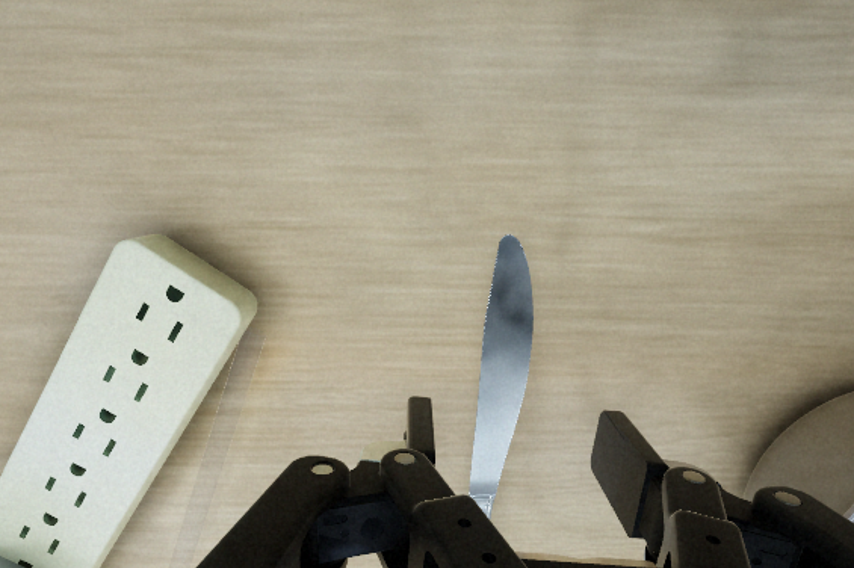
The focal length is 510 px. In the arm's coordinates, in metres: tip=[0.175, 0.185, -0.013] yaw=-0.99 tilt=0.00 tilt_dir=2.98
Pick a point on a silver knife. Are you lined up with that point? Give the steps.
Silver knife: at (498, 346)
Where the gripper would land: (493, 375)
Gap right in the image: about 0.000 m
Gap up in the image: about 0.013 m
Image right, in the arm's axes = (cos(yaw), sin(yaw)) = (cos(-0.99), sin(-0.99)) = (0.549, -0.836)
Image up, in the arm's axes = (-sin(yaw), cos(yaw)) = (0.836, 0.549)
Move = gap right * image right + gap up * image up = 0.000 * (0.549, -0.836) + 0.013 * (0.836, 0.549) = (0.011, 0.007) m
Target = tip + move = (0.175, 0.185) + (0.011, 0.007) = (0.186, 0.192) m
Length of the move = sqrt(0.011^2 + 0.007^2) = 0.013 m
Lined up (within 0.02 m)? 0.013 < 0.02, so yes
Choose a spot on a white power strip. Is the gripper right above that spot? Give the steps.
White power strip: at (124, 375)
Where the gripper would land: (493, 375)
Gap right in the image: about -0.142 m
Gap up in the image: about -0.001 m
Image right, in the arm's axes = (cos(yaw), sin(yaw)) = (cos(-0.99), sin(-0.99)) = (0.549, -0.836)
Image up, in the arm's axes = (-sin(yaw), cos(yaw)) = (0.836, 0.549)
Move = gap right * image right + gap up * image up = -0.142 * (0.549, -0.836) + (-0.001) * (0.836, 0.549) = (-0.079, 0.118) m
Target = tip + move = (0.175, 0.185) + (-0.079, 0.118) = (0.096, 0.303) m
Length of the move = sqrt((-0.079)^2 + 0.118^2) = 0.142 m
Lined up (within 0.02 m)? 0.142 >= 0.02, so no
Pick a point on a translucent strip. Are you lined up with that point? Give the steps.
Translucent strip: at (221, 444)
Where the gripper would land: (493, 375)
Gap right in the image: about -0.113 m
Gap up in the image: about -0.038 m
Image right, in the arm's axes = (cos(yaw), sin(yaw)) = (cos(-0.99), sin(-0.99)) = (0.549, -0.836)
Image up, in the arm's axes = (-sin(yaw), cos(yaw)) = (0.836, 0.549)
Move = gap right * image right + gap up * image up = -0.113 * (0.549, -0.836) + (-0.038) * (0.836, 0.549) = (-0.094, 0.074) m
Target = tip + move = (0.175, 0.185) + (-0.094, 0.074) = (0.081, 0.259) m
Length of the move = sqrt((-0.094)^2 + 0.074^2) = 0.120 m
Lined up (within 0.02 m)? 0.120 >= 0.02, so no
